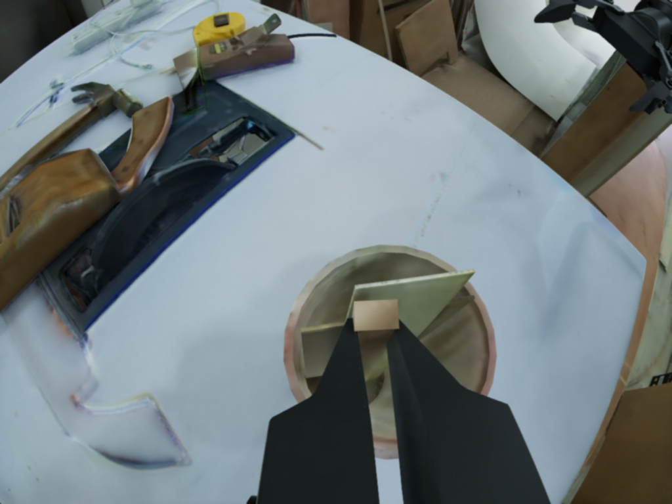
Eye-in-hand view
Q: is the camera less than 8 cm away from the brown wooden hand plane seen at <52, 202>
A: no
Q: From this vantage point, how far off is the small brown block plane seen at <244, 47> in centimetres?
A: Close to 30.5 cm.
Q: How far into the scene is the spot at pixel <487, 336>, counting from the camera in centimetres?
A: 11.5 cm from the camera.
Q: The spot at pixel <85, 422> and the white power strip seen at <83, 41>: which is further from the camera?
A: Probably the white power strip seen at <83, 41>.
Q: Estimate how far from the lens the spot at pixel <260, 176> is. (Unit: centimetres)
A: The camera is 27.5 cm from the spot at pixel <260, 176>.
Q: Could you tell me how far apart the small brown block plane seen at <244, 47> and the white power strip seen at <83, 41> really are in centimetres?
A: Close to 28.9 cm.
Q: Between the spot at pixel <275, 411> and the spot at pixel <256, 281>, which is further from where the shot was taken?
A: That would be the spot at pixel <256, 281>.
